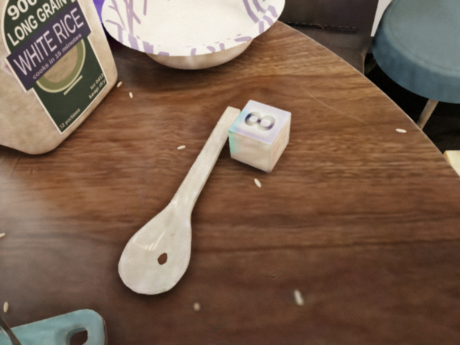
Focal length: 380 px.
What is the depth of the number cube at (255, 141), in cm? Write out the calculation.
Physical size ≈ 4.0 cm
Opposite edges: (247, 164), (270, 106)
Size in pixels = √((270 - 247)² + (164 - 106)²) = 62 px
Distance = focal length × physical size / size in pixels = 380 × 4.0 / 62 = 24.5 cm
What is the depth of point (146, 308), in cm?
20.3
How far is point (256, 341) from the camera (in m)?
0.190
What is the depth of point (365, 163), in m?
0.249
